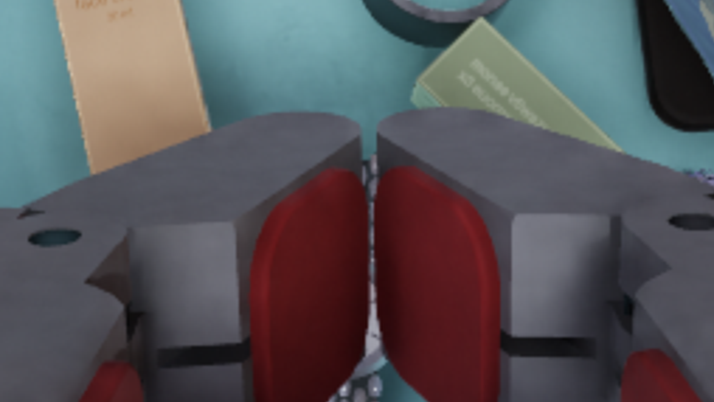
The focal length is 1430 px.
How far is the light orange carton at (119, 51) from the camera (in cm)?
32.0
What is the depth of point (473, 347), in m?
0.176
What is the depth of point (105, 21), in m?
0.323
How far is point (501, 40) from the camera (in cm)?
32.1
